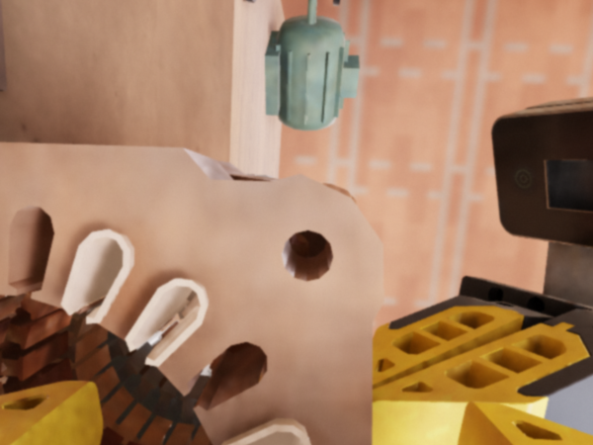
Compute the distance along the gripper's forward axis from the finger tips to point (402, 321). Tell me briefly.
Estimated 6.0 cm.
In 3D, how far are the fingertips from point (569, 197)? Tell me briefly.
12.4 cm away.
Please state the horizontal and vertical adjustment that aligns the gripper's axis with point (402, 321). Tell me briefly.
Go 3.6 cm right and 2.1 cm down.
